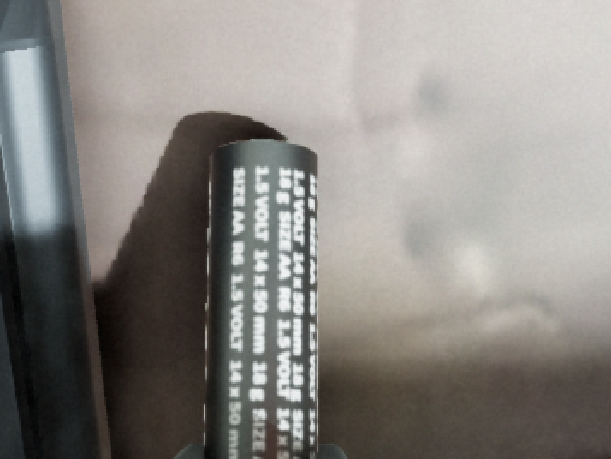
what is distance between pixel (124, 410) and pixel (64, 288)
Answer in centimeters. 2.9 centimetres
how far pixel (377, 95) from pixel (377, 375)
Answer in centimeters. 4.4 centimetres
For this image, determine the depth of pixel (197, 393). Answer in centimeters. 16.2 centimetres
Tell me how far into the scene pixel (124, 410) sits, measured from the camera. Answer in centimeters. 16.4 centimetres
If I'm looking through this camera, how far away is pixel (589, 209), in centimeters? 14.8 centimetres
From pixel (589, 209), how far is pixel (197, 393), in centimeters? 6.4 centimetres
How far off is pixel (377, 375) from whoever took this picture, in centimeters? 16.0 centimetres
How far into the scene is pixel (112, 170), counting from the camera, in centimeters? 14.8 centimetres
